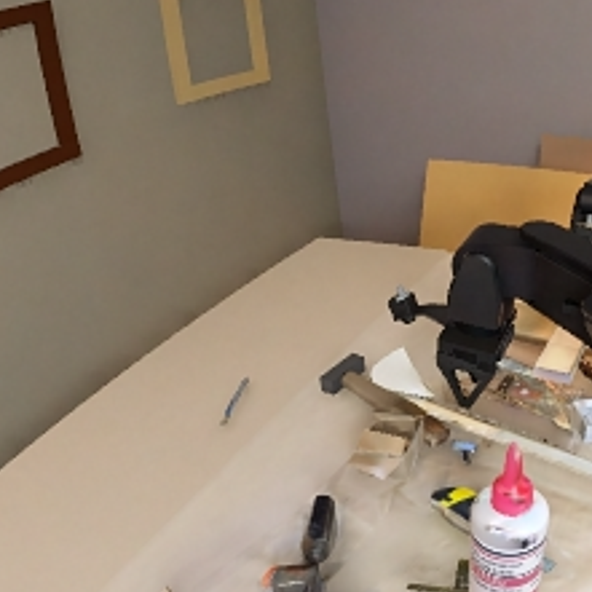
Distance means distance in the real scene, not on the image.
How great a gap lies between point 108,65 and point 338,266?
825mm

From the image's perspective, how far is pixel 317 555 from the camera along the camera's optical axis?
0.596 metres

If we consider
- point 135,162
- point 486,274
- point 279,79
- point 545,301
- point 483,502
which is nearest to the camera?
point 483,502

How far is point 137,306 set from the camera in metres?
1.720

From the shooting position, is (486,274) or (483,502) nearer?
(483,502)

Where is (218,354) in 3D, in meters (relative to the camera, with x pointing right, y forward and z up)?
(-0.140, 1.095, -0.103)

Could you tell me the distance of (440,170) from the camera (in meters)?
1.968

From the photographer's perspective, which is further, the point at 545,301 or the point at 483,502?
the point at 545,301

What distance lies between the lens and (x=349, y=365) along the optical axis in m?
0.934

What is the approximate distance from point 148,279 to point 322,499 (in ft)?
3.936

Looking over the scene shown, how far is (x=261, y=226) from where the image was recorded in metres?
2.092

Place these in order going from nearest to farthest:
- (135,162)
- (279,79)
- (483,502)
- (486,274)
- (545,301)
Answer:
(483,502)
(545,301)
(486,274)
(135,162)
(279,79)

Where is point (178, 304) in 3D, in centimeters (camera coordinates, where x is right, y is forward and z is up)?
(-35.7, 184.2, -1.8)

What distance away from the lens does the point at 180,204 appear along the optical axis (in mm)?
1796

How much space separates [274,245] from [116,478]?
1416mm

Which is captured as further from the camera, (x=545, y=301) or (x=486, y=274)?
(x=486, y=274)

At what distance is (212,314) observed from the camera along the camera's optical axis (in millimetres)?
1254

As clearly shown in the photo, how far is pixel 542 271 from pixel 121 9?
1415 mm

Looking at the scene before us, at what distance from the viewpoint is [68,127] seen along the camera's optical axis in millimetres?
1428

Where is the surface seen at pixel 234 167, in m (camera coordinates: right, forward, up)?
(-0.203, 1.947, 0.414)

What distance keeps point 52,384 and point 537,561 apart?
4.512 feet

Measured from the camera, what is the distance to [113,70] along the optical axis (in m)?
1.527

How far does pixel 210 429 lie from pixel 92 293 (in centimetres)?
84.1
